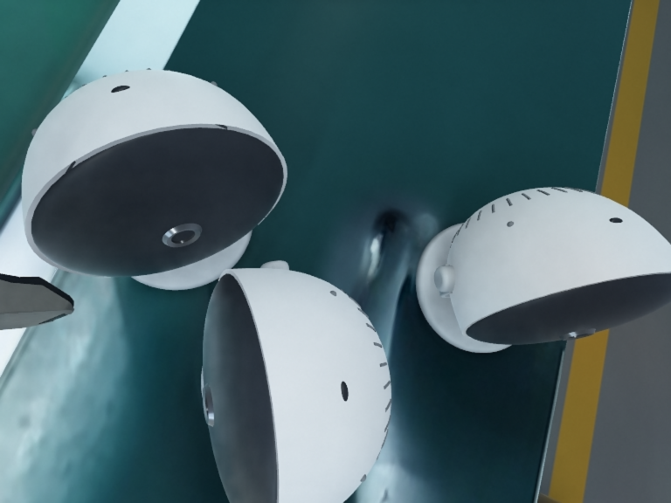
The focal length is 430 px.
Give the 3D distance separating the white rounded appliance at [138, 208] and the point at [668, 49]. -> That's roughly 196.3 cm.
Relative to the camera, is the point at [668, 49] farther off than the point at [239, 122]? Answer yes or no. -> Yes
Pick the farther one: the point at [594, 89] or the white rounded appliance at [138, 208]. -> I'd go with the point at [594, 89].
Need the closer of the point at [478, 461] and the point at [598, 362] to the camera. -> The point at [478, 461], I think.
Measure how much further back the point at [508, 347] is relative to the point at [212, 454]. -> 5.6 cm.
Straight-line distance, the point at [598, 362] to the point at [594, 89]? -> Close to 105.3 cm.
